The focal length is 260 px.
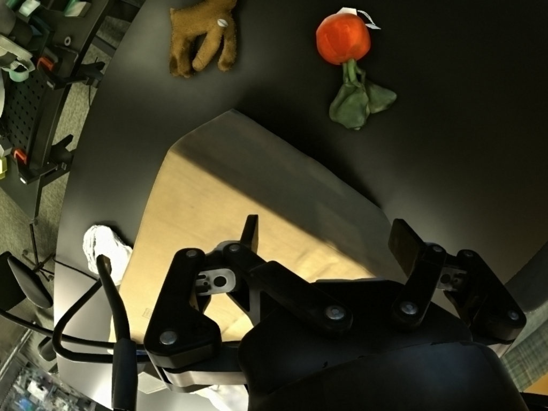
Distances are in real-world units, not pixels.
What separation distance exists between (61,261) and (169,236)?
77.6cm

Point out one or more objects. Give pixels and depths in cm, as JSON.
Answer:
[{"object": "brown moose", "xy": [214, 12], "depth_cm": 31.6}]

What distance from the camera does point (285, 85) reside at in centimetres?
40.5

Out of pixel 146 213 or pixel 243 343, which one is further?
pixel 146 213

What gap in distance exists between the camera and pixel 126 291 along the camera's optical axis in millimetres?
273

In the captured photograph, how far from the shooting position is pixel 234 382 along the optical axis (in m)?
0.070

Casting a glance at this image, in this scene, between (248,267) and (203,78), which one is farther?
(203,78)

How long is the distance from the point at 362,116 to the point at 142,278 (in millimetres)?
398

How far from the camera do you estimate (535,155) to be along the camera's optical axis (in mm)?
401

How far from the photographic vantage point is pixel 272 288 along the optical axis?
0.087m

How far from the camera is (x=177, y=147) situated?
0.203m

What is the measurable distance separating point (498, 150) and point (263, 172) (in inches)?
20.89

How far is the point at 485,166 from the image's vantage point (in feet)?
1.425

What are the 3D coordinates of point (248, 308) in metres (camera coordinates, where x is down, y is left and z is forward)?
(0.046, 0.011, 0.110)

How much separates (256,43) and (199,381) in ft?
1.460

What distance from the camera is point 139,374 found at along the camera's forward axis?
11.86 inches

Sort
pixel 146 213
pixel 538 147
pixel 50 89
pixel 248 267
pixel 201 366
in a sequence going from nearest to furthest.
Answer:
pixel 201 366, pixel 248 267, pixel 146 213, pixel 50 89, pixel 538 147

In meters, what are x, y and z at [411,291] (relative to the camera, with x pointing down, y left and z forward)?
(0.031, -0.049, 0.080)
